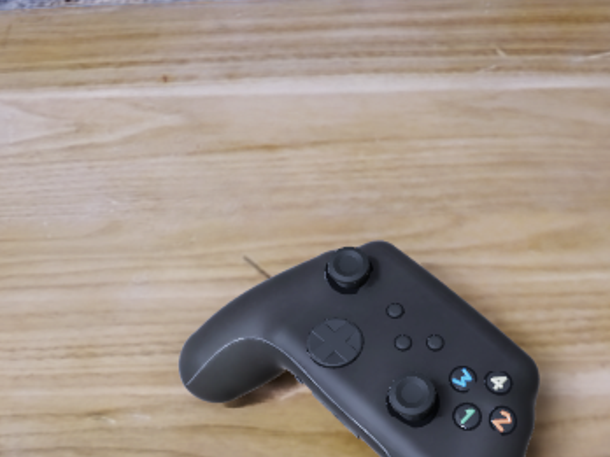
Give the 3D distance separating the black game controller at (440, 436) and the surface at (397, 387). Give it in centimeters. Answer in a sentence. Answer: From the black game controller at (440, 436) to the surface at (397, 387) it is 2.6 cm.
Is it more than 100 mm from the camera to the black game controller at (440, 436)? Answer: yes
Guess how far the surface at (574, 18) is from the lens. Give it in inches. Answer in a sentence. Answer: The camera is separated from the surface at (574, 18) by 19.5 in.
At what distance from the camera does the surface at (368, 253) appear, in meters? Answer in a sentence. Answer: From the viewpoint of this photo, the surface at (368, 253) is 0.386 m away.
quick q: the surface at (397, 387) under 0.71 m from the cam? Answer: yes
